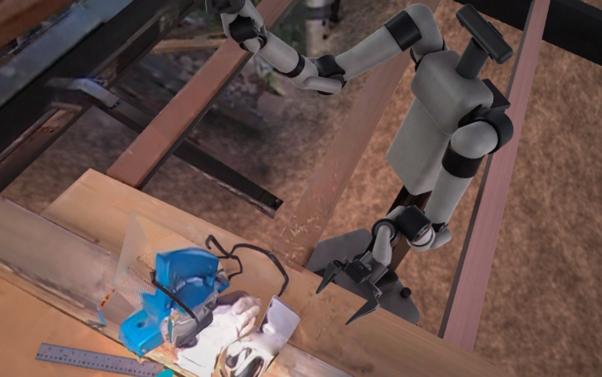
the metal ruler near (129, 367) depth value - 4.2 ft
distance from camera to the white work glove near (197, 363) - 4.1 ft
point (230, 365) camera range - 4.1 ft
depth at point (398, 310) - 7.6 ft
